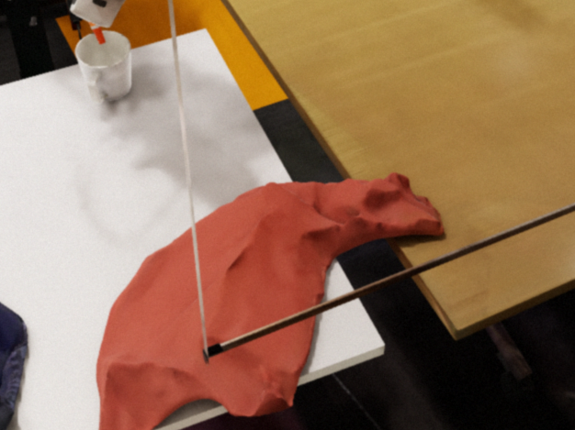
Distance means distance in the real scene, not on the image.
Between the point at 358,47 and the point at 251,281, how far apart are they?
0.612m

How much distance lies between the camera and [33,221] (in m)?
1.618

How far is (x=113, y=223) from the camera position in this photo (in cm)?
161.5

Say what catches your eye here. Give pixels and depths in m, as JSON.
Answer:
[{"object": "white mug", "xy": [114, 67], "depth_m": 1.723}]

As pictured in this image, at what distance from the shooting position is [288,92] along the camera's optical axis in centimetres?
181.7

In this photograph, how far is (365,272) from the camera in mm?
2440

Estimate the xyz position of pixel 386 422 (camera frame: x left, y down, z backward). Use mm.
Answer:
(-212, 447, -2188)

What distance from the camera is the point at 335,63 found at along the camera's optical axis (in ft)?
6.061

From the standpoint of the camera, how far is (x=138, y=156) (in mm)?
1706

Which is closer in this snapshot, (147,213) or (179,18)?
(147,213)

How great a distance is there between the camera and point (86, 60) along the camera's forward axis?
1786 mm

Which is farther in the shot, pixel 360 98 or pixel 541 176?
pixel 360 98

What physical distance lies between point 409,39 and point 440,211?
414 mm

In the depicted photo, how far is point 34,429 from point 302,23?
92.5 cm

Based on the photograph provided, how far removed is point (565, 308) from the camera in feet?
7.783

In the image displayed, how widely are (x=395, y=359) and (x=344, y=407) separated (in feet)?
0.552

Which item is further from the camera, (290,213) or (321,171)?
(321,171)

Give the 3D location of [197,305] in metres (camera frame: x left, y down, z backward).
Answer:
(0.128, 0.128, -1.434)
